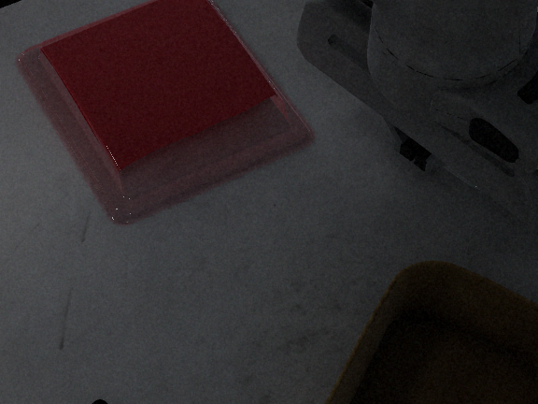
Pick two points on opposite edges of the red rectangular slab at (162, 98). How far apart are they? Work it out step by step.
True size ~ 15.1 cm
Edges: (62, 143), (257, 57)
Size in pixels = sqrt((257 - 62)**2 + (143 - 57)**2) = 213 px
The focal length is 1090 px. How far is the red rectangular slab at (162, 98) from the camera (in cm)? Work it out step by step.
Depth = focal length * true size / size in pixels = 1090 * 15.1 / 213 = 77.3 cm
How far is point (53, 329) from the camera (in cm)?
68.4
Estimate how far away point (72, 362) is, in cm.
67.2
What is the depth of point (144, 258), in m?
0.714
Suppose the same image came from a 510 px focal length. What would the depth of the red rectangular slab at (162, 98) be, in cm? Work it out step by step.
Depth = focal length * true size / size in pixels = 510 * 15.1 / 213 = 36.2 cm
